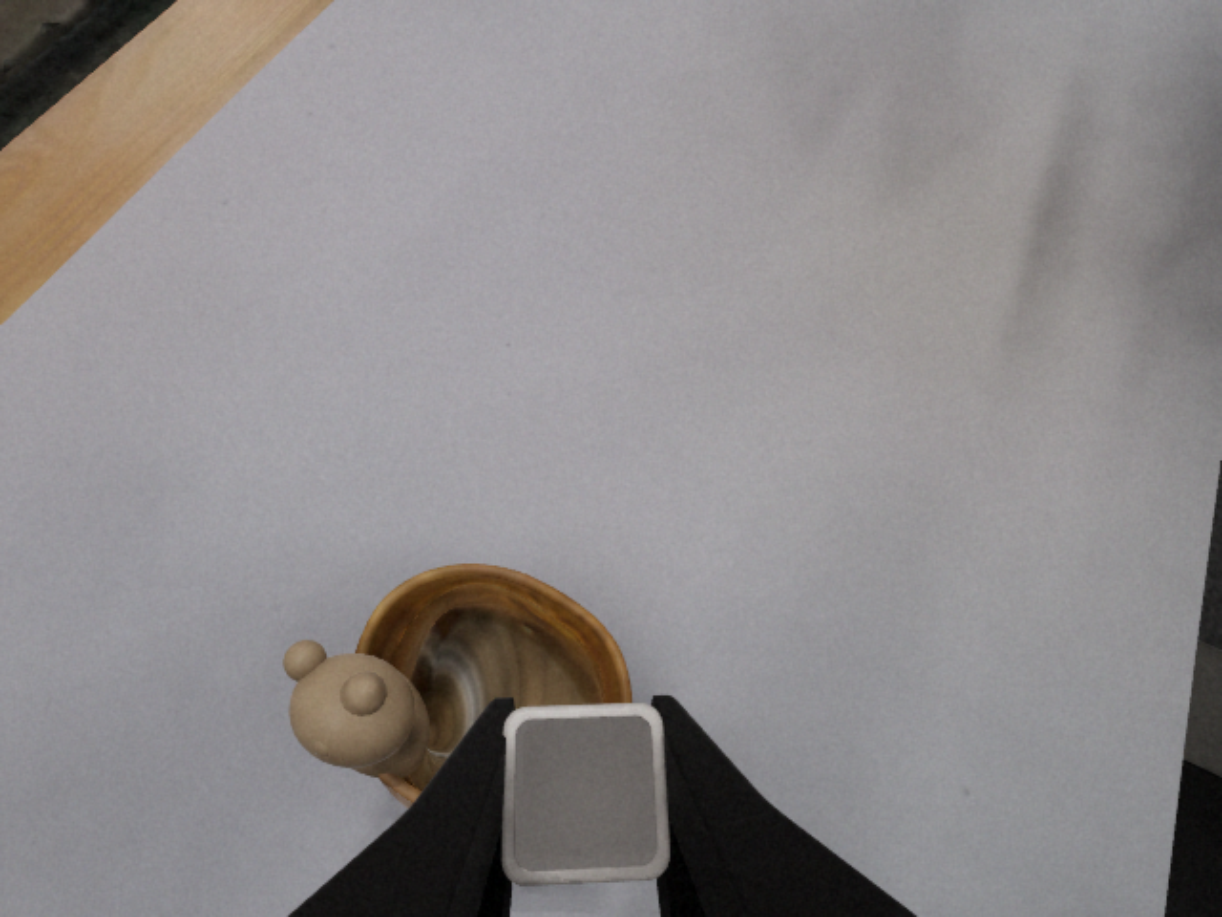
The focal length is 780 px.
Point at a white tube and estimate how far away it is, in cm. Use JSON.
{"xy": [602, 791], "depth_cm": 10.6}
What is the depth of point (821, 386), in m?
0.345
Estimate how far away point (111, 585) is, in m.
0.287
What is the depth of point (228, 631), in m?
0.282
